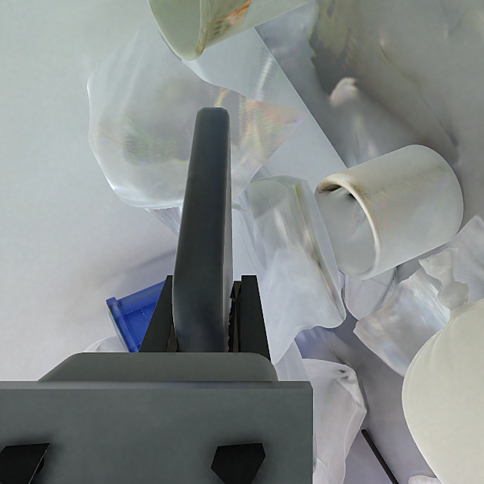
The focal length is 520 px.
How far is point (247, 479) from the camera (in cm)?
3.7
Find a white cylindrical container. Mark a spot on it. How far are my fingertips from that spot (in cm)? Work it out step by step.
Where the fingertips would meet: at (212, 317), depth ≈ 14.5 cm
White cylindrical container: at (368, 231), depth ≈ 48.2 cm
Ahead = object depth − fingertip depth = 48.2 − 14.5 = 33.7 cm
Right of the fingertips ≈ 12.6 cm
Down from the fingertips ≈ -3.0 cm
Straight-line distance = √(ahead² + right² + down²) = √(33.7² + 12.6² + (-3.0)²) = 36.1 cm
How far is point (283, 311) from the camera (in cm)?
50.9
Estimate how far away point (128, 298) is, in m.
1.146
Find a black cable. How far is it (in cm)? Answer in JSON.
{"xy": [377, 454], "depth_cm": 76.6}
